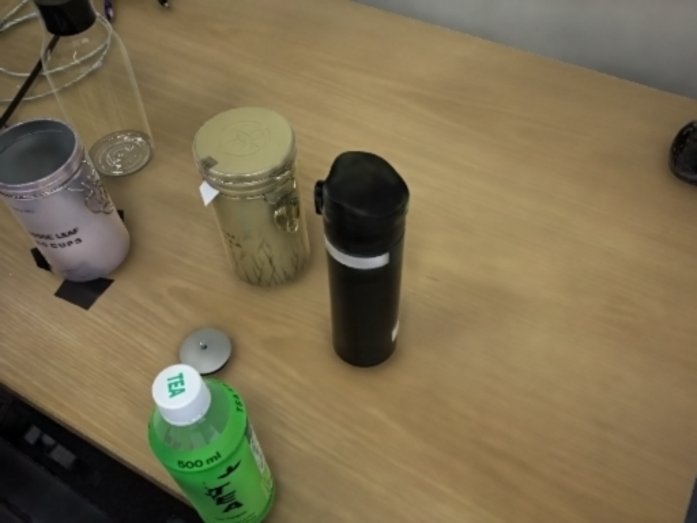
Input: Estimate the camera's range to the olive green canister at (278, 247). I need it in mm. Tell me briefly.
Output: Depth: 648 millimetres.
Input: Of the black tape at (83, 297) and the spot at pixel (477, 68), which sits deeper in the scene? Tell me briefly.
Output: I think the spot at pixel (477, 68).
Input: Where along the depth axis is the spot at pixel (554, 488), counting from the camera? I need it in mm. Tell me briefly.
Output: 556 millimetres.
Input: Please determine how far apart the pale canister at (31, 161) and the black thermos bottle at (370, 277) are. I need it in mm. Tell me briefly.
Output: My estimate is 390 millimetres.
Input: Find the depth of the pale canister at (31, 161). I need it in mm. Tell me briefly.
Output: Somewhere near 668 millimetres.
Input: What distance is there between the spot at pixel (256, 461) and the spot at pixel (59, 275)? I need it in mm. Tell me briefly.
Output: Straight line: 363 millimetres.
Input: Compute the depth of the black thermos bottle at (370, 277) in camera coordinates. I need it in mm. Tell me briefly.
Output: 514 millimetres, roughly.
